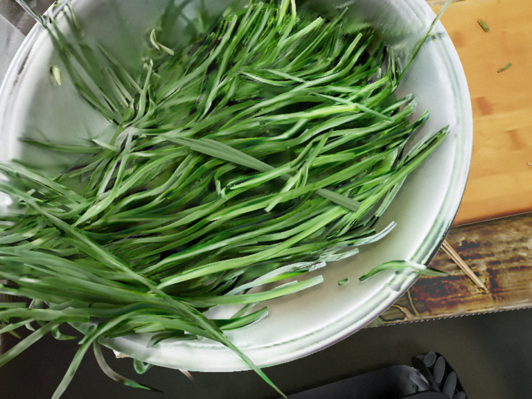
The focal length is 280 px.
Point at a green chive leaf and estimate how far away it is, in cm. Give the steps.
Position in the image: (296, 176)
Endpoints: (282, 192), (333, 130)
Apparent span = √((333 − 282)² + (192 − 130)²) = 80 px
Real span ≈ 7.1 cm
Depth = focal length × real span / apparent span = 280 × 7.1 / 80 = 24.9 cm
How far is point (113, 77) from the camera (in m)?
0.307
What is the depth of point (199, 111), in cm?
29.4
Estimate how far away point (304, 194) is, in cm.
23.5
